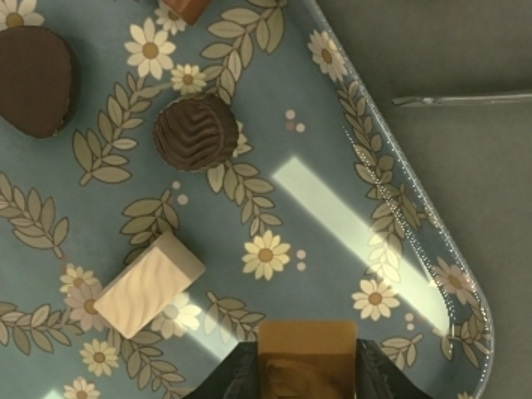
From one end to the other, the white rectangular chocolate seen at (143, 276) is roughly 4 cm.
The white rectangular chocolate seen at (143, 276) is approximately 2 cm in width.
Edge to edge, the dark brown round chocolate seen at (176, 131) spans 3 cm.
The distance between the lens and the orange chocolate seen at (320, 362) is 13 cm.
